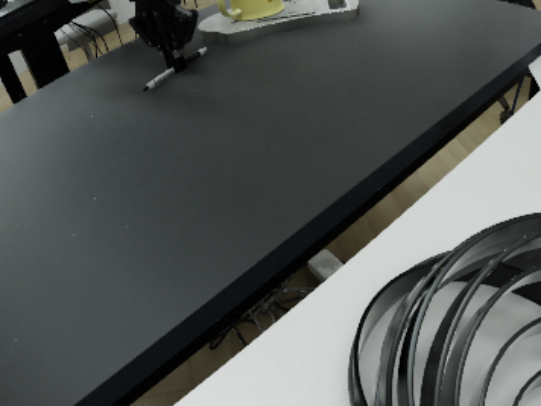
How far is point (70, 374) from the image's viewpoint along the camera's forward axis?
0.27 meters

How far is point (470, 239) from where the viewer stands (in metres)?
0.20

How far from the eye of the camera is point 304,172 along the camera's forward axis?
388mm

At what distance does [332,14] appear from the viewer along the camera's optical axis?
2.220 feet

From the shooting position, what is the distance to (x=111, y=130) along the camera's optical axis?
1.776 ft

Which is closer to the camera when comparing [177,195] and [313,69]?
[177,195]

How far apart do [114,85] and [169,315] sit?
0.49 m

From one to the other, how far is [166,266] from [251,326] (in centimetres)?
87.2

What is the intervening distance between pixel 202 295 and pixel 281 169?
146 millimetres

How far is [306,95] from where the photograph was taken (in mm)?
501

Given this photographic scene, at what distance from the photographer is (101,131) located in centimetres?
54.6

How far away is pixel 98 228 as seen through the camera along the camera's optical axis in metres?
0.39

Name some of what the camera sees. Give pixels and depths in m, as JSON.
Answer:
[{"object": "silver metal plate", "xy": [313, 6], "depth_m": 0.714}]

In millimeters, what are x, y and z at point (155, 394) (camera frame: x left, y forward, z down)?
(303, 1047, 489)

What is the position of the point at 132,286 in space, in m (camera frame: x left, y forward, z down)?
(0.106, 0.324, 0.063)

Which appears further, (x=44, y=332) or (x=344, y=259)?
(x=344, y=259)

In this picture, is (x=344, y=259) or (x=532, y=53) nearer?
(x=532, y=53)

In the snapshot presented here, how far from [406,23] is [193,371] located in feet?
3.09
